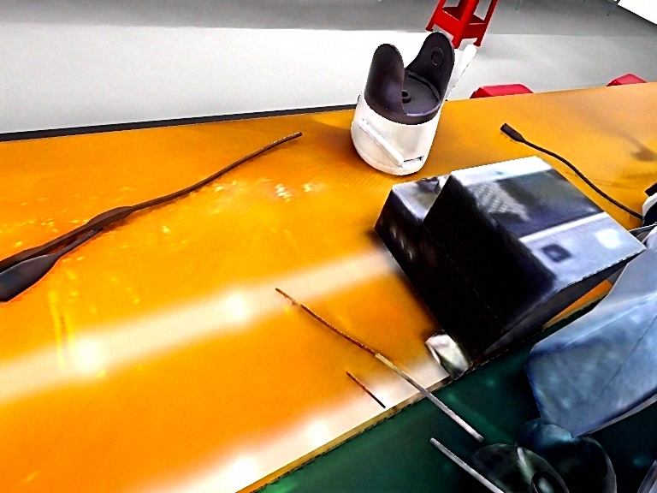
Quick check: width of the box located at [509, 283], in millimeters? Just the number.

177

The small block located at [456, 355]: how wide, in millimeters? Just the number.

25

Work out how far the dark cord located at [28, 253] is from the camera's viewpoint. Measure in millimeters. Just the number.

328

